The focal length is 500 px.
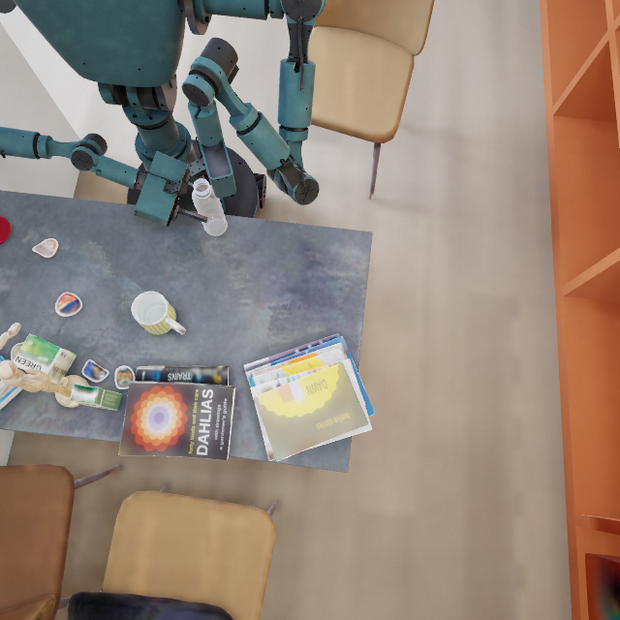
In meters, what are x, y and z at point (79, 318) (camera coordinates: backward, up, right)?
(-1.194, -0.020, -0.549)

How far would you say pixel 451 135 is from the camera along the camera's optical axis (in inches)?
88.96

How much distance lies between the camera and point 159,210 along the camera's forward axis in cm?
111.3

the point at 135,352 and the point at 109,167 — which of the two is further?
the point at 135,352

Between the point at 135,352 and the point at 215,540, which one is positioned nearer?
the point at 135,352

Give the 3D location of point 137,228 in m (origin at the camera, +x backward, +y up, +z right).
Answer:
(-1.266, 0.207, -0.438)

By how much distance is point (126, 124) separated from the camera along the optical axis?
7.251 ft

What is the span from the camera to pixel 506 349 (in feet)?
6.511

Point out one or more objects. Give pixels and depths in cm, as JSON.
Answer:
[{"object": "dark flower book", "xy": [168, 411], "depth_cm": 109.2}, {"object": "grey book", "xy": [269, 358], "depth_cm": 115.8}, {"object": "yellow sun book", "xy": [324, 418], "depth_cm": 103.8}]

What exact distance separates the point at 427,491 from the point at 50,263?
144.5 centimetres

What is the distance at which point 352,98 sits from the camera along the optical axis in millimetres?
1767

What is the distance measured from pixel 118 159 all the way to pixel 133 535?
1.542 meters

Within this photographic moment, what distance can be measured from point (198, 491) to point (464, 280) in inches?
52.01

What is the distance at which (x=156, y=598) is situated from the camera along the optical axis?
124.9cm

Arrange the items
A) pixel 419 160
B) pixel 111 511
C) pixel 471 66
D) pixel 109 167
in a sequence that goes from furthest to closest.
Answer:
pixel 471 66 → pixel 419 160 → pixel 111 511 → pixel 109 167

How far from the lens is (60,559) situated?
1308 millimetres

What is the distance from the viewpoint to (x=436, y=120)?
89.71 inches

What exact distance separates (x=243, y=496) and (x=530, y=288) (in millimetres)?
1401
